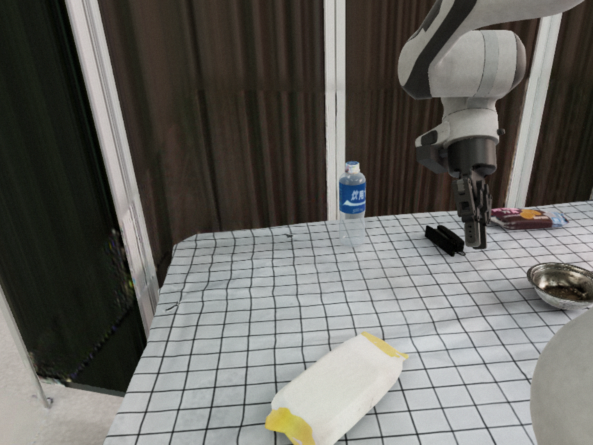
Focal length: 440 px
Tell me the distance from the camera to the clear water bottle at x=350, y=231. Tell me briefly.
Maybe 103.7 cm.
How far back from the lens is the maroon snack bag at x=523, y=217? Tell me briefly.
Looks like 109.0 cm.
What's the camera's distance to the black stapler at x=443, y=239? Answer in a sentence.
It's about 102.1 cm away.
